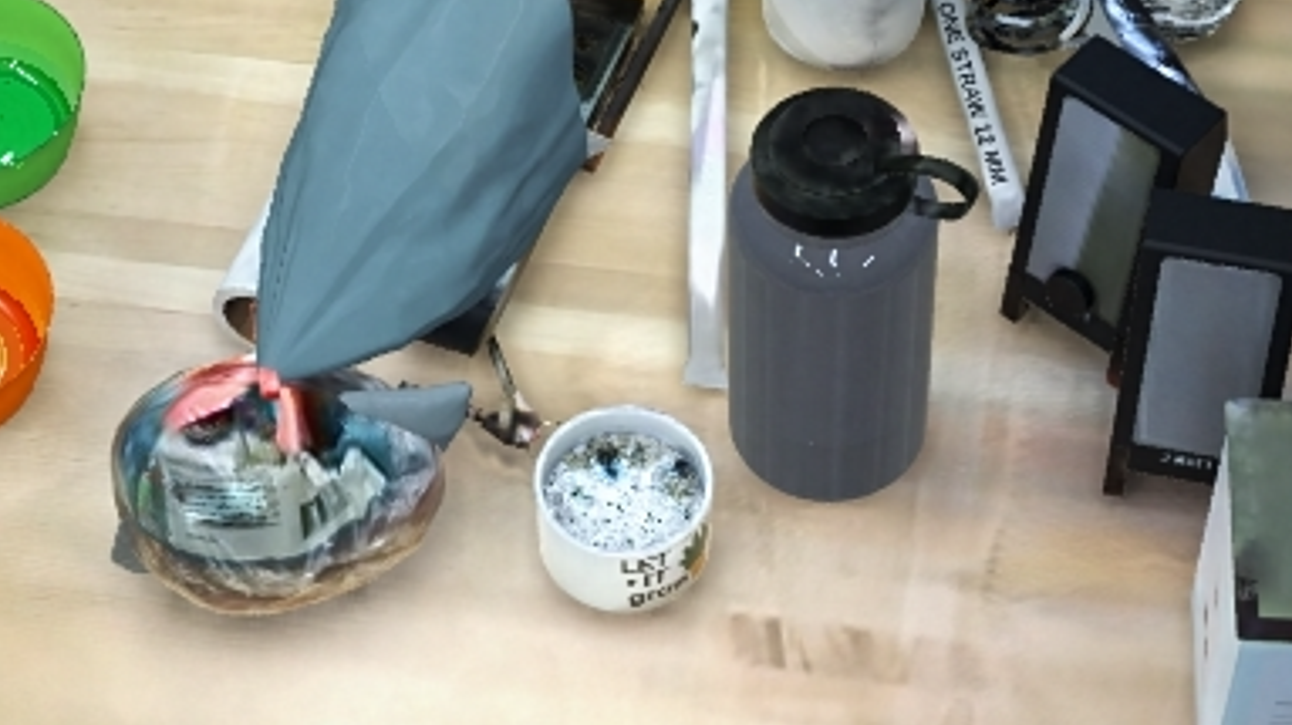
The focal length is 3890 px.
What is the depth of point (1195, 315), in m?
1.68
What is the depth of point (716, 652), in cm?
174.9
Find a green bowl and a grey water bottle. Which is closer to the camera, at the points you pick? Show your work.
Green bowl: pixel (5, 133), depth ≈ 195.2 cm
Grey water bottle: pixel (797, 402), depth ≈ 172.9 cm
Compare the depths: 172.9 < 195.2
Closer to the camera: grey water bottle
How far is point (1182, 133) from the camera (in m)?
1.70
